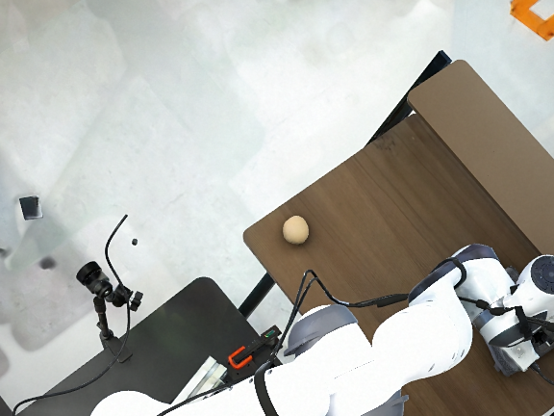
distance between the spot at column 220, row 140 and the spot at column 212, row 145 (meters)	0.03
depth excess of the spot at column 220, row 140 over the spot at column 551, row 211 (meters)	0.96
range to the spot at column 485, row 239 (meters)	2.55
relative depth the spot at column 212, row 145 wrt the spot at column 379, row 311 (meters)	0.90
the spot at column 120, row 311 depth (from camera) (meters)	3.21
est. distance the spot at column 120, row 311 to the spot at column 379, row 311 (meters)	0.93
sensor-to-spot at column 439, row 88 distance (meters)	2.53
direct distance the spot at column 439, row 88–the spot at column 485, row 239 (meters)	0.31
